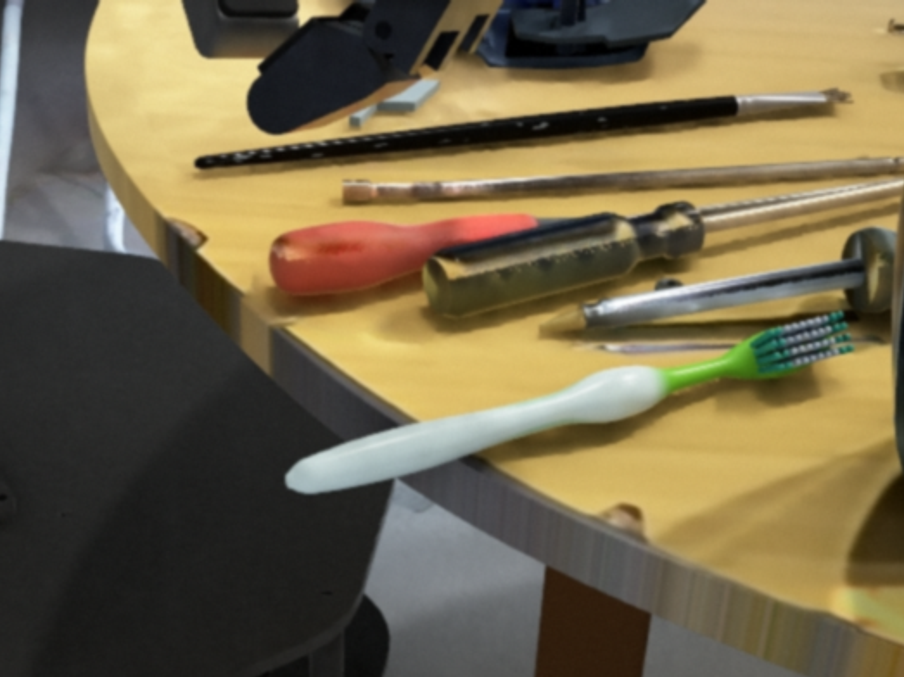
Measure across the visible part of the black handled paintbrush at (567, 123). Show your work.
Actual size ≈ 24.8 cm
Endpoints: (193, 163), (849, 93)
Size in the image = √((849 − 193)² + (163 − 93)²) = 660 px
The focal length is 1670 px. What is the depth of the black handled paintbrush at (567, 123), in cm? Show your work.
Distance from the camera = focal length × actual size ÷ size in the image = 1670 × 24.8 ÷ 660 = 62.8 cm
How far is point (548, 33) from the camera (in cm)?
63.9
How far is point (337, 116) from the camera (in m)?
0.379
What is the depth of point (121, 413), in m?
1.119
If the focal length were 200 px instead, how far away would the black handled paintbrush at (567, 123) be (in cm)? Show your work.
Distance from the camera = focal length × actual size ÷ size in the image = 200 × 24.8 ÷ 660 = 7.5 cm
